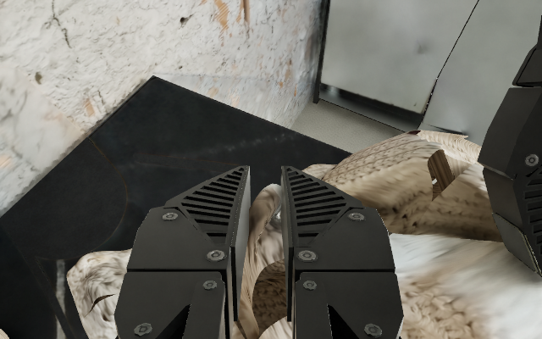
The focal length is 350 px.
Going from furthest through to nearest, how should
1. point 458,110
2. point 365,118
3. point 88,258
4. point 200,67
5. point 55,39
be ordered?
1. point 365,118
2. point 458,110
3. point 200,67
4. point 55,39
5. point 88,258

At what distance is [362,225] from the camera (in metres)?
0.10

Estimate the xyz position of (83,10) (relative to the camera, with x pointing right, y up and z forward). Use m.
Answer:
(-0.235, 0.199, 0.442)

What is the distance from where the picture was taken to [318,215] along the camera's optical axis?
4.40 inches

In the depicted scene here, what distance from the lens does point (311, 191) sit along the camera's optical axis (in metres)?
0.13

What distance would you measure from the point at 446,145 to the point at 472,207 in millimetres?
84

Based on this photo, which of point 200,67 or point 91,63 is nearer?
point 91,63

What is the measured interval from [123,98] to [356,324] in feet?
1.89

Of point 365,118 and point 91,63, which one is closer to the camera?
point 91,63

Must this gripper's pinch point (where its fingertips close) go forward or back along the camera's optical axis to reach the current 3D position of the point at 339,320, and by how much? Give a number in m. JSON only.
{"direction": "back", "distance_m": 0.087}

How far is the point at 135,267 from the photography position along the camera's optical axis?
0.08 m

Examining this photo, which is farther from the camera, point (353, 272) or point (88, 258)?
point (88, 258)

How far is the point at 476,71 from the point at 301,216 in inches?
46.55

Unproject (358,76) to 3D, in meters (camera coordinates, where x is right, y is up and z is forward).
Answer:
(0.325, 0.344, 1.306)

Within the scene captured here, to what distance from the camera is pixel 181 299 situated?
73mm

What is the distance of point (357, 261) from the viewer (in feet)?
0.28

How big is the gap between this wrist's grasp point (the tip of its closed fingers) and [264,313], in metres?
0.14

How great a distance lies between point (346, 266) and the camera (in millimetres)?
84

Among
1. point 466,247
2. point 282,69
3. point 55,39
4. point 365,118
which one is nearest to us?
point 466,247

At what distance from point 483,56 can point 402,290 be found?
1096 millimetres

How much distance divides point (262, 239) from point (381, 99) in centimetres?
129.1

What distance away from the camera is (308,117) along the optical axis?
4.964 feet

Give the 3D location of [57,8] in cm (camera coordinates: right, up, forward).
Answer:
(-25.1, 18.9, 41.4)

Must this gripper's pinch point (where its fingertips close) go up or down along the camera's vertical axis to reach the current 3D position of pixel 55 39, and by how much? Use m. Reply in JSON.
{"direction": "up", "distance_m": 0.169}

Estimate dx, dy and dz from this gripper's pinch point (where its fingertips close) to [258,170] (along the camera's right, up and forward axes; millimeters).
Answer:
(-15, 10, 331)

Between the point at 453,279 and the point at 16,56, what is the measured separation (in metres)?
0.47

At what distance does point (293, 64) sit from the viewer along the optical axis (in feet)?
3.92
